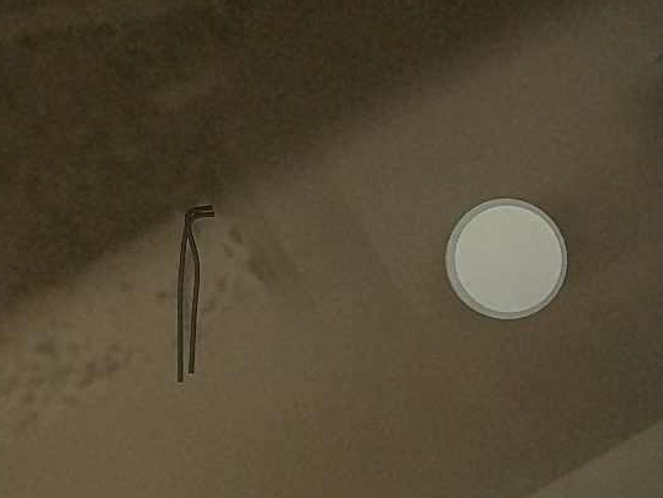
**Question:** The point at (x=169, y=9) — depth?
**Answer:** 114 centimetres

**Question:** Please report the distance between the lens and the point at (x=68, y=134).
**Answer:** 114 centimetres

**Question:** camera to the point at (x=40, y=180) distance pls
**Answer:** 114 centimetres

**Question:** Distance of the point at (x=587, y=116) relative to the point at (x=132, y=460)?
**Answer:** 46 centimetres

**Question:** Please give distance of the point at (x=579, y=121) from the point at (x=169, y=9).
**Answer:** 34 centimetres

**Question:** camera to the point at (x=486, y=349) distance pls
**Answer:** 112 centimetres

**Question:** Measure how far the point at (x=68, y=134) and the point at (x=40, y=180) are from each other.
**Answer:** 4 centimetres

